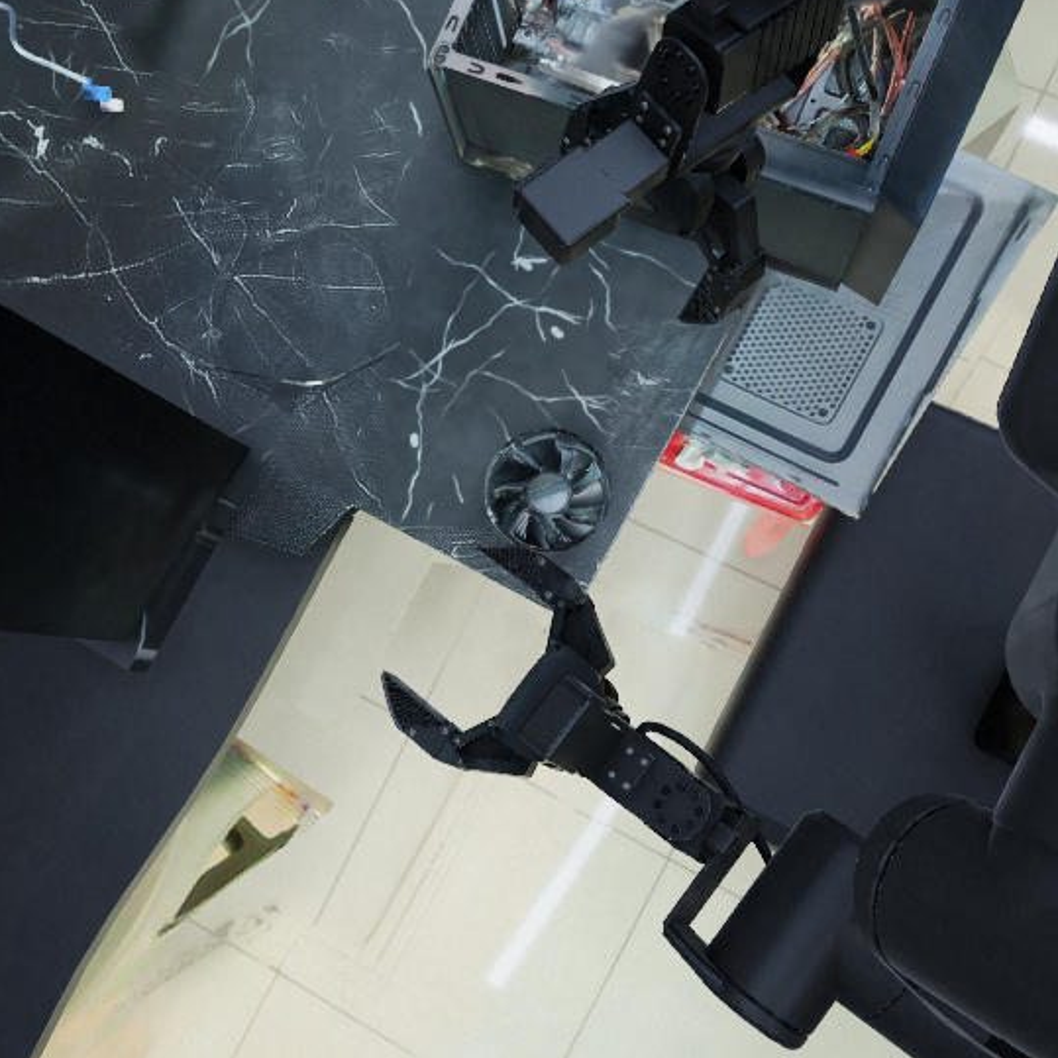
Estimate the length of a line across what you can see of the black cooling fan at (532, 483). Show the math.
Real size ≈ 9.8 cm
Endpoints: (488, 468), (606, 510)
Size in pixels = √((606 − 488)² + (510 − 468)²) = 125 px
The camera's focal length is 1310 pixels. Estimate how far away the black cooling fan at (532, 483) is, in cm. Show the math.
Depth = focal length × real size / size in pixels = 1310 × 9.8 / 125 = 102.7 cm
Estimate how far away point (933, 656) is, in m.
1.531
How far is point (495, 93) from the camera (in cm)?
99.9
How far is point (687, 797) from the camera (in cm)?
78.3
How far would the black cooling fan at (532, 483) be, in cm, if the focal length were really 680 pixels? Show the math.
Depth = focal length × real size / size in pixels = 680 × 9.8 / 125 = 53.3 cm
